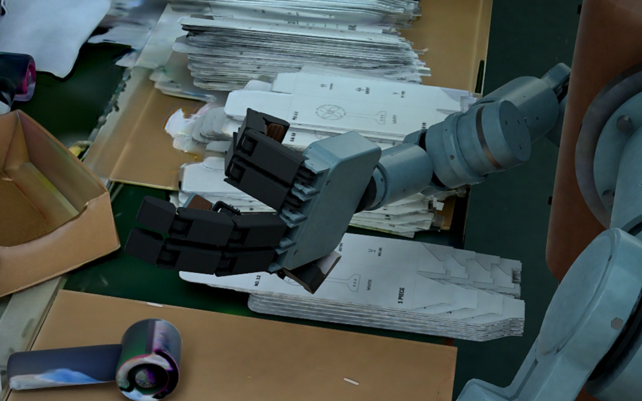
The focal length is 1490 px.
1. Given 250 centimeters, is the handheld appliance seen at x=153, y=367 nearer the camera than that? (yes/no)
yes
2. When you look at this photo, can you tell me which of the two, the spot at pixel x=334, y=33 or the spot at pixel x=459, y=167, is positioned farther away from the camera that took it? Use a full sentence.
Out of the spot at pixel x=334, y=33 and the spot at pixel x=459, y=167, the one further from the camera is the spot at pixel x=334, y=33.
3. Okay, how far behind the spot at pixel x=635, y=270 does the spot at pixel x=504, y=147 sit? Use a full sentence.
The depth of the spot at pixel x=504, y=147 minus the depth of the spot at pixel x=635, y=270 comes out to 50 centimeters.
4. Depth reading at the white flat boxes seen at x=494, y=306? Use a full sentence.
The white flat boxes seen at x=494, y=306 appear at a camera distance of 149 centimeters.
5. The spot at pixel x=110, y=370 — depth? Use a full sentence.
The distance from the camera to the spot at pixel x=110, y=370 is 137 centimeters.
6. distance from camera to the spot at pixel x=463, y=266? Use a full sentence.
Along the camera's viewing axis, the spot at pixel x=463, y=266 is 154 centimeters out.
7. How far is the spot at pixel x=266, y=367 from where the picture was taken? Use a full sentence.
The distance between the lens and the spot at pixel x=266, y=367 is 143 centimeters.
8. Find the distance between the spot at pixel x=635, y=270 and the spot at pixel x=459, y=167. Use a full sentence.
Going straight from the spot at pixel x=635, y=270 to the spot at pixel x=459, y=167 covers 53 centimeters.
